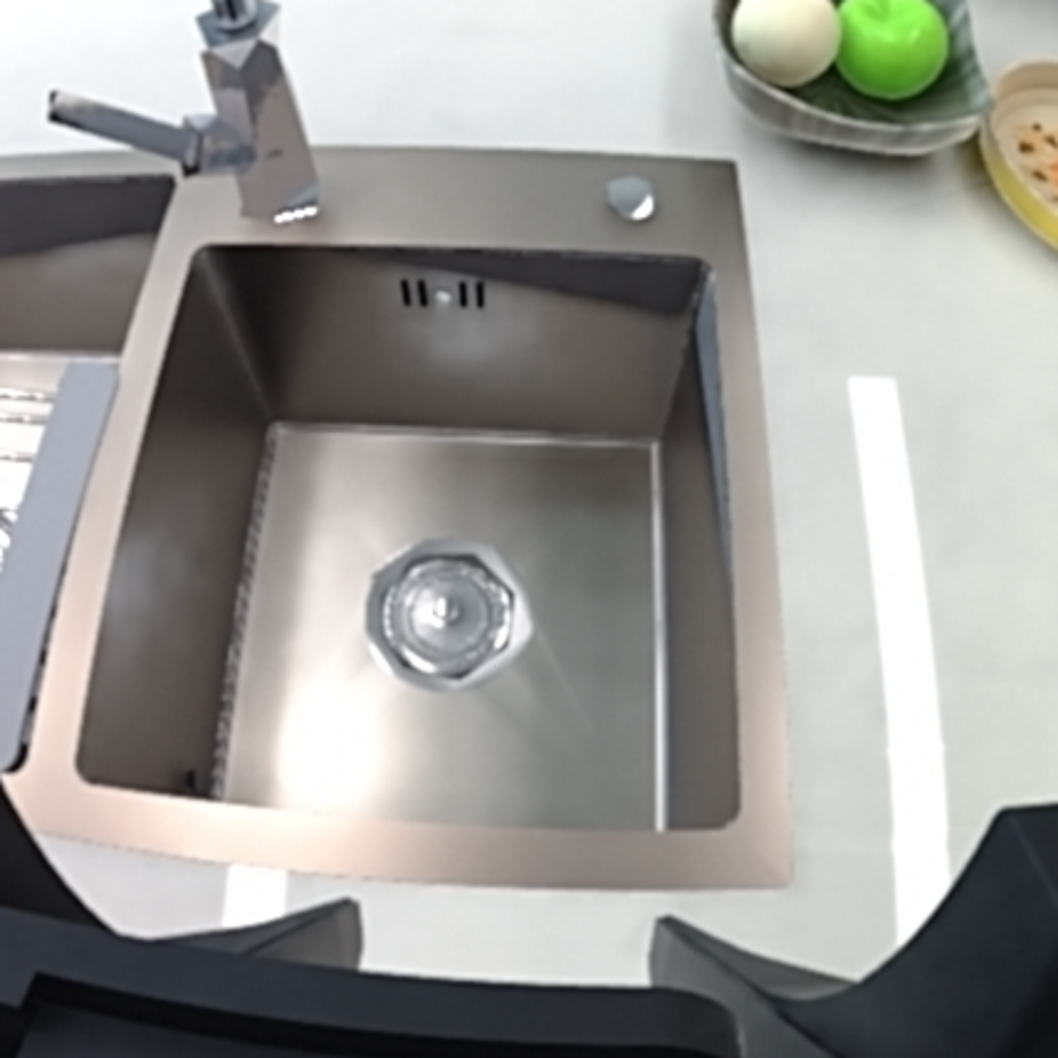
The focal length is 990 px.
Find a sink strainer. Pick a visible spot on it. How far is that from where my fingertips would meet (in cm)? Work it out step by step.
Where the fingertips would meet: pixel (506, 930), depth ≈ 14.3 cm
Sink strainer: pixel (426, 609), depth ≈ 64.7 cm
Ahead = object depth - fingertip depth = 64.7 - 14.3 = 50.4 cm
Right of the fingertips ≈ -7.2 cm
Down from the fingertips ≈ 4.8 cm
Total distance = √(ahead² + right² + down²) = √(50.4² + (-7.2)² + 4.8²) = 51.1 cm
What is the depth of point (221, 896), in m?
0.370
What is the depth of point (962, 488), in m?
0.476
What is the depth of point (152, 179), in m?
0.576
